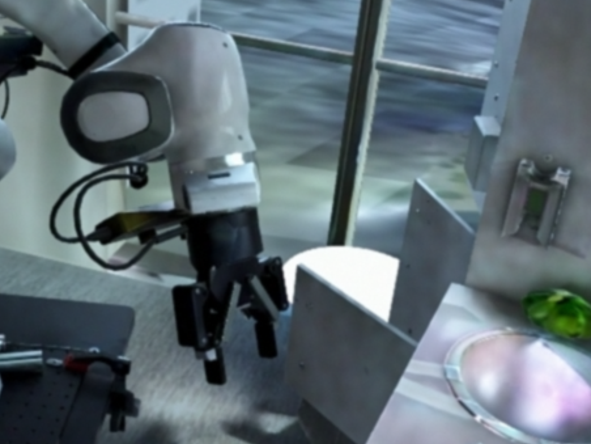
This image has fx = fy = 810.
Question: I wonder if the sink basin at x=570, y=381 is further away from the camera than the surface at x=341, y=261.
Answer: No.

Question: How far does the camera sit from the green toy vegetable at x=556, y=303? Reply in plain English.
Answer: Approximately 74 centimetres.

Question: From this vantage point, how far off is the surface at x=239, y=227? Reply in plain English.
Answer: Approximately 78 centimetres.

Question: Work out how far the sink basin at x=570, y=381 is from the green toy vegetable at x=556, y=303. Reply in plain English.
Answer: Close to 7 centimetres.

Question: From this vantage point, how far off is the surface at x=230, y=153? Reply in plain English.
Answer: Roughly 76 centimetres.

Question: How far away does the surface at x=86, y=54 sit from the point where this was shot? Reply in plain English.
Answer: It's 87 centimetres away.

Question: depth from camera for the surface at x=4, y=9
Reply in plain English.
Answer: Approximately 83 centimetres.

